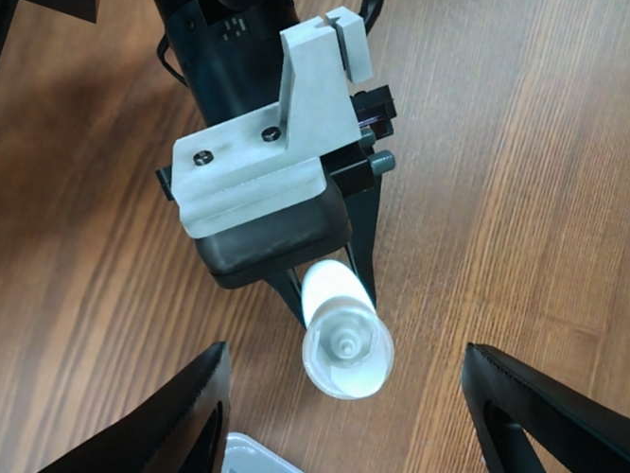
- measured depth of the point at (x=393, y=299): 27.1 centimeters.
- the point at (x=562, y=402) observed depth: 6.4 centimeters.
- camera-to-point at (x=273, y=69) distance: 15.6 centimeters.
- the point at (x=104, y=383) distance from lens: 27.2 centimeters.
